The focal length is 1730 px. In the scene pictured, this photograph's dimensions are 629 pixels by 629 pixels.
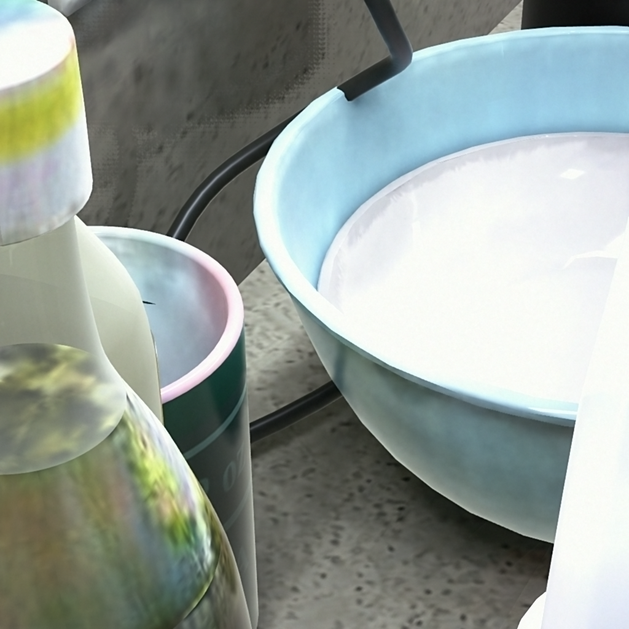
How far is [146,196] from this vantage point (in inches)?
22.15

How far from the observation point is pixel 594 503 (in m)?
0.125

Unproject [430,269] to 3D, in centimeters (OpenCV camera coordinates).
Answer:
(3.8, -1.5, 56.7)

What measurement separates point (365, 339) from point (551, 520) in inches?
2.86

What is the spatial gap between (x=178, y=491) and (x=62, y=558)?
0.081 feet

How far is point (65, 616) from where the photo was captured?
261 millimetres

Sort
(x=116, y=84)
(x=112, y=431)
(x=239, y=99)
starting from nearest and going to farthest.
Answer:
(x=112, y=431) → (x=116, y=84) → (x=239, y=99)

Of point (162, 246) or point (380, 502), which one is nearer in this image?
point (162, 246)

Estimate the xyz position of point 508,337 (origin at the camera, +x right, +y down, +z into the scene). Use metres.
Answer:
(0.062, 0.007, 0.549)

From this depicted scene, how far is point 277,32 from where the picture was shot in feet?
2.025

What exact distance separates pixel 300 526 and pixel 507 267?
4.58 inches

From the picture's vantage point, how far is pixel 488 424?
0.432 m

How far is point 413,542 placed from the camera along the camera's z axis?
52.1 centimetres

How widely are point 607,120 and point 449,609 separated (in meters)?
0.191

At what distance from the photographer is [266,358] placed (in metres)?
0.601

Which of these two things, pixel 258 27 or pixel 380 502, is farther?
pixel 258 27

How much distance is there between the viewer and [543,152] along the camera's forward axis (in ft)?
1.941

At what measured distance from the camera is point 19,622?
0.260m

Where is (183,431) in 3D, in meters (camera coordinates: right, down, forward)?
(-0.031, 0.028, 0.414)

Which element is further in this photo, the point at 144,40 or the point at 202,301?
the point at 144,40

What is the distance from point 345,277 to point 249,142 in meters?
0.101

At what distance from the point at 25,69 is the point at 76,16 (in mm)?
281

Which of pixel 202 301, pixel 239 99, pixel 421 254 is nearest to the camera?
pixel 202 301
